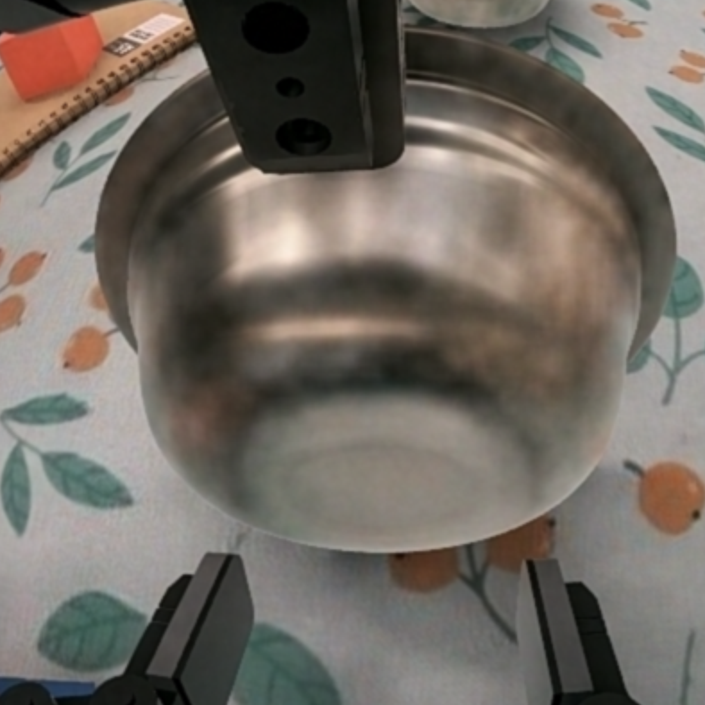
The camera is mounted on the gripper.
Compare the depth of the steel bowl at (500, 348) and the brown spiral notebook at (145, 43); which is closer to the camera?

steel bowl

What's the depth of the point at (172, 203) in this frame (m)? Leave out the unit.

0.094

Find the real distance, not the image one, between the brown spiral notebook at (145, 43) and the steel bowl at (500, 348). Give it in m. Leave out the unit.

0.375

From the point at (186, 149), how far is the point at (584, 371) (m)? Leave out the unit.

0.076

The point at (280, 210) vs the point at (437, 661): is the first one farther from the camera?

No.

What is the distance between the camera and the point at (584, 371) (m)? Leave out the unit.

0.082

